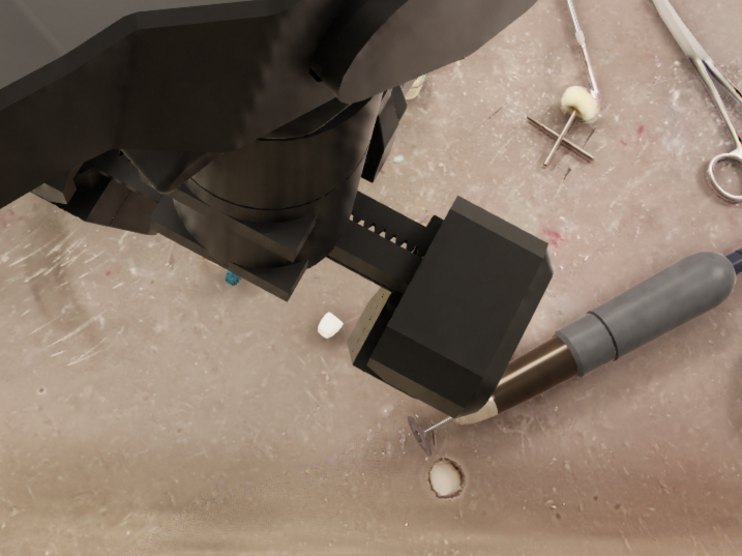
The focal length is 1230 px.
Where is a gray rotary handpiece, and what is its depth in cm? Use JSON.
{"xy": [616, 329], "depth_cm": 57.3}
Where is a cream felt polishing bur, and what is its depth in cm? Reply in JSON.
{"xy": [574, 105], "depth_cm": 61.1}
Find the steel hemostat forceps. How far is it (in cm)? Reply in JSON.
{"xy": [669, 12], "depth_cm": 64.3}
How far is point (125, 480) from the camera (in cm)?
56.2
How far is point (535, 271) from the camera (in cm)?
38.3
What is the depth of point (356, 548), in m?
0.563
